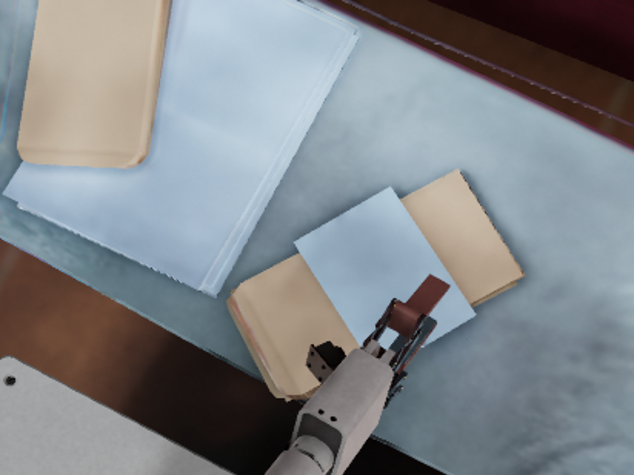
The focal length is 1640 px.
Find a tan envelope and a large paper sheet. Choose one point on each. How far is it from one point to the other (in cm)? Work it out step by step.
Tan envelope: at (85, 73), depth: about 157.7 cm
Large paper sheet: at (213, 88), depth: about 158.5 cm
Gap across the image: about 12.2 cm
Depth gap = 158.5 - 157.7 = 0.8 cm
Distance = sqrt(gap across the image^2 + depth gap^2) = sqrt(12.2^2 + 0.8^2) = 12.2 cm
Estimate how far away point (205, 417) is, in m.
1.938
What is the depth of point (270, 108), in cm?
158.1
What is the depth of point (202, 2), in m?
1.614
